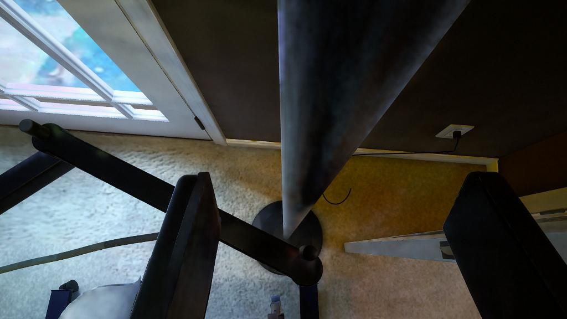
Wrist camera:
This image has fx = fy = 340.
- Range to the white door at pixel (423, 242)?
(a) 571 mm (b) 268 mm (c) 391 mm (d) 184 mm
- a
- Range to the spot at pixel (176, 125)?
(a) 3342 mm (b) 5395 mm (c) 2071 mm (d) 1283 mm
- d
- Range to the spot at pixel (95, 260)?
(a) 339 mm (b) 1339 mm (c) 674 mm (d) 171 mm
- b
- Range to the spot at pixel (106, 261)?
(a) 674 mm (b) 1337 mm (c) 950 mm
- b
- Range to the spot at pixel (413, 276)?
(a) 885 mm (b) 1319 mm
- b
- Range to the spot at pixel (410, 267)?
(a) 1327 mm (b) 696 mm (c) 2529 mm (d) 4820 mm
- a
